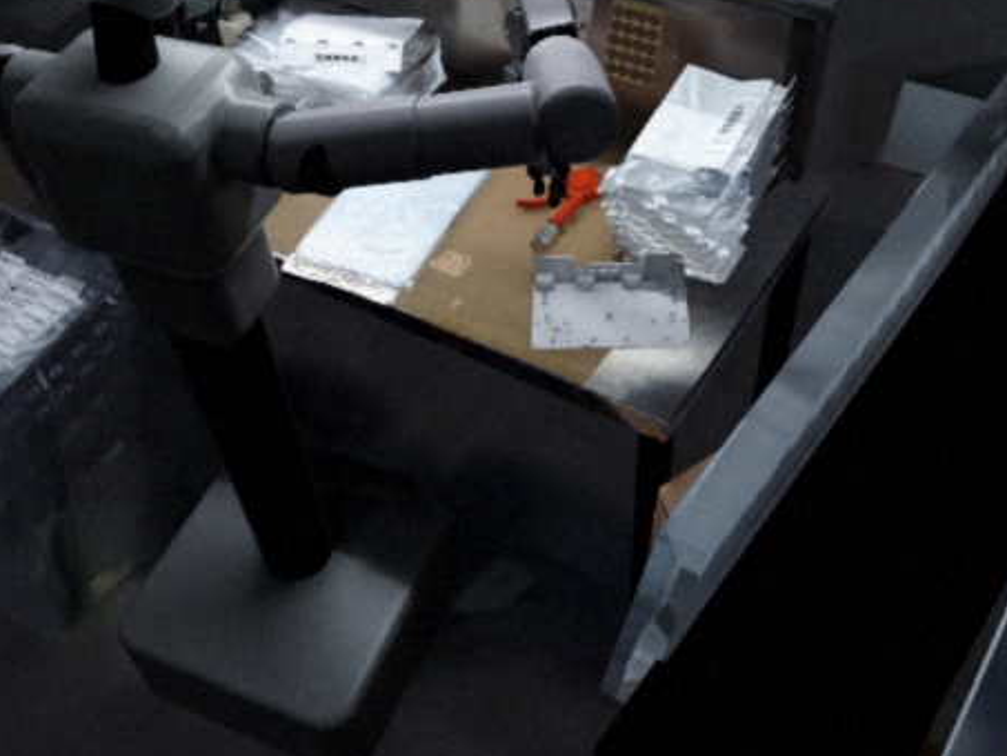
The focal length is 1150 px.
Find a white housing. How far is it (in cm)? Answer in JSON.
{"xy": [661, 316], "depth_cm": 164.4}
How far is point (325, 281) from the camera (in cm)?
178.4
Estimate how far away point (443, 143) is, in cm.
119.1
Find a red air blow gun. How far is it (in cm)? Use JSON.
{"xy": [579, 196], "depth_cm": 180.1}
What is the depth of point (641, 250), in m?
1.690
